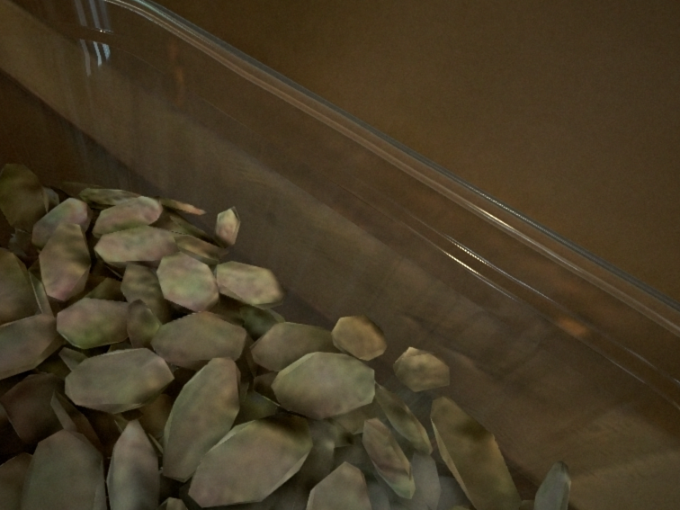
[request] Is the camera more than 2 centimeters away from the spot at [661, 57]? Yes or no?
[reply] yes
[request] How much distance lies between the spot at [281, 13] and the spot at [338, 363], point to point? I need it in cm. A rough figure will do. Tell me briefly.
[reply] Roughly 8 centimeters in a straight line.
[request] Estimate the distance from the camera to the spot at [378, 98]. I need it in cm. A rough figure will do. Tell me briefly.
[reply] 7 centimeters.
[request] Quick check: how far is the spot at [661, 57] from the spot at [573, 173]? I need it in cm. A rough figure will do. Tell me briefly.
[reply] Estimated: 2 centimeters.
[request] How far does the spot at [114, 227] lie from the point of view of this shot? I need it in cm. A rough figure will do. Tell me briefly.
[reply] It's 8 centimeters away.
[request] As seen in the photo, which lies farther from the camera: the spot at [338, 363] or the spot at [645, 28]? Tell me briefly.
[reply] It would be the spot at [338, 363].
